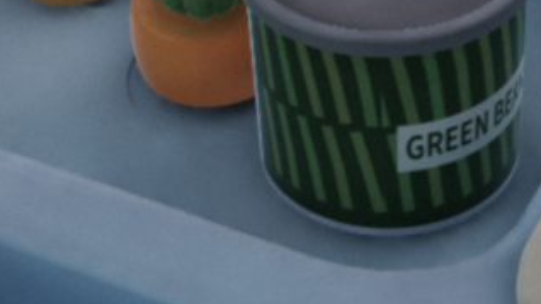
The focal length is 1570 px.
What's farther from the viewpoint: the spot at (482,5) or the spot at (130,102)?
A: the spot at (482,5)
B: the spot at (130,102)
B
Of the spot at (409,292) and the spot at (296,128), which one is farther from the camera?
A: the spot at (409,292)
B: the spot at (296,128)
B
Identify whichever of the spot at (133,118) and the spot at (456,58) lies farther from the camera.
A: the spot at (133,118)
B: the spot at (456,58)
A
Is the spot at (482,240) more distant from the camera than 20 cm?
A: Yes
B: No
A
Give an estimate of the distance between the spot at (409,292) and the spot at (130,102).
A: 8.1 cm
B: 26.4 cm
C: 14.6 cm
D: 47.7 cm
C
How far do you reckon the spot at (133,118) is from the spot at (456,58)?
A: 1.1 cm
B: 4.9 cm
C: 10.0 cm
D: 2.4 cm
C
